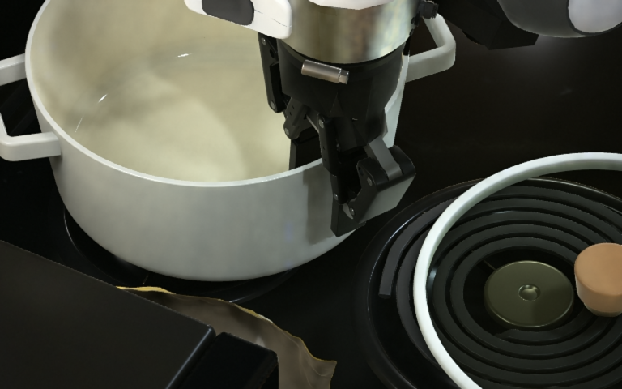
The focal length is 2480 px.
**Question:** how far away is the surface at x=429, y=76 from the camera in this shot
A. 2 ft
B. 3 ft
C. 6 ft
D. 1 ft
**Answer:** C.

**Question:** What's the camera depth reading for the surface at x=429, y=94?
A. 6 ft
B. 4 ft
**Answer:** A.

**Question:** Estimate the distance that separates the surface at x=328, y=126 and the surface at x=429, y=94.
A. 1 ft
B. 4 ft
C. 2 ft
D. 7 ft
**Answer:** A.

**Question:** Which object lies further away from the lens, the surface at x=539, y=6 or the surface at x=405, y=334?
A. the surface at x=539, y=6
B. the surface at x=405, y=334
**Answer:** B.

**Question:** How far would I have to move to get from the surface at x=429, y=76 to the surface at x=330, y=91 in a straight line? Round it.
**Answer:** 1 ft.

